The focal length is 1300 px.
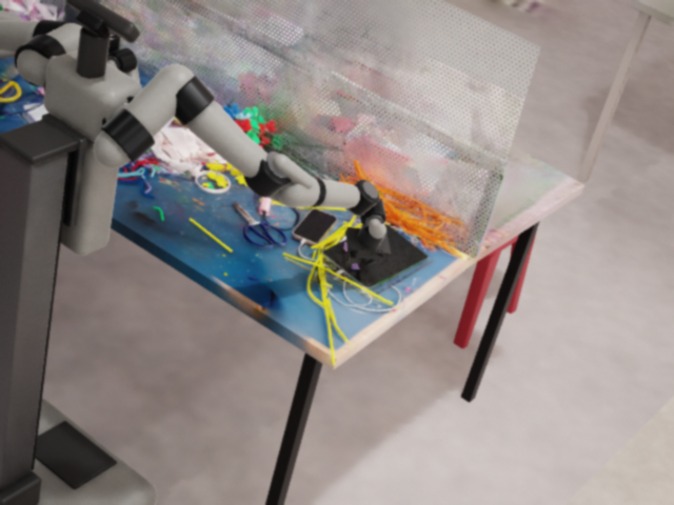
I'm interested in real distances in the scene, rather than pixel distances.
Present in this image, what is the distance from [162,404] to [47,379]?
346 millimetres

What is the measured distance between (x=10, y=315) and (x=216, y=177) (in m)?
0.743

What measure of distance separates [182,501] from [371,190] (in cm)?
117.5

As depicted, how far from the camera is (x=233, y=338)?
418.7 centimetres

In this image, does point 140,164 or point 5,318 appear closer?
point 5,318

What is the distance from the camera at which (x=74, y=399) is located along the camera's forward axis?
3.799 meters

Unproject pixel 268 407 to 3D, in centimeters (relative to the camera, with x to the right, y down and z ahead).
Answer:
(-21.0, 47.2, 395.1)

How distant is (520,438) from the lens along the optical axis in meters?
4.091

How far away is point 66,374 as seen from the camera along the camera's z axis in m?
3.880

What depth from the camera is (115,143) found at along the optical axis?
2.565 metres

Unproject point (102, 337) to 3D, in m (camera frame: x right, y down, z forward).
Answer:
(-0.731, 0.264, 4.052)

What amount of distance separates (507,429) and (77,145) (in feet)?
6.465

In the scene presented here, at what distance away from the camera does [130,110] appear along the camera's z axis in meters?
2.581

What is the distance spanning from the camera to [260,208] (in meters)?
3.246

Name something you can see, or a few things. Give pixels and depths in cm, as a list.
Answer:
- phone (317,219): 326.8 cm
- blue handled scissors (249,218): 321.4 cm

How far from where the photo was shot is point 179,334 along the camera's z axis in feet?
13.601

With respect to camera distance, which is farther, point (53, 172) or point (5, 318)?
point (5, 318)
